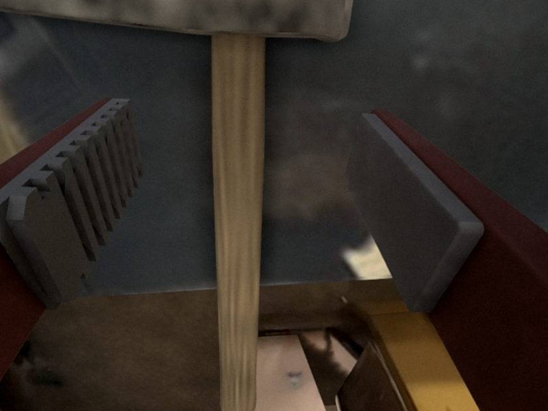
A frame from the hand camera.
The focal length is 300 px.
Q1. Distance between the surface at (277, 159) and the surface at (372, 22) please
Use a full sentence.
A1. A straight line from the surface at (277, 159) to the surface at (372, 22) would be 3.0 inches long.

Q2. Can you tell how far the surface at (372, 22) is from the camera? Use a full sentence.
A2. The surface at (372, 22) has a depth from the camera of 5.3 inches.

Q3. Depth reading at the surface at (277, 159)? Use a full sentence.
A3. The surface at (277, 159) lies at roughly 6.3 inches from the camera.

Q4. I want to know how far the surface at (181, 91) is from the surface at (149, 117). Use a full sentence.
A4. From the surface at (181, 91) to the surface at (149, 117) it is 0.8 inches.

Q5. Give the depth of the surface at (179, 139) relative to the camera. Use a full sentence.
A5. In this image, the depth of the surface at (179, 139) is roughly 5.9 inches.

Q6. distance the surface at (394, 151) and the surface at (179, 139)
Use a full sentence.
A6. The Euclidean distance from the surface at (394, 151) to the surface at (179, 139) measures 4.8 inches.

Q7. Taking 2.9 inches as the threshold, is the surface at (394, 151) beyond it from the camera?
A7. no

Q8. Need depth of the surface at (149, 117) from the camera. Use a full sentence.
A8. Looking through the camera, the surface at (149, 117) is about 5.7 inches away.

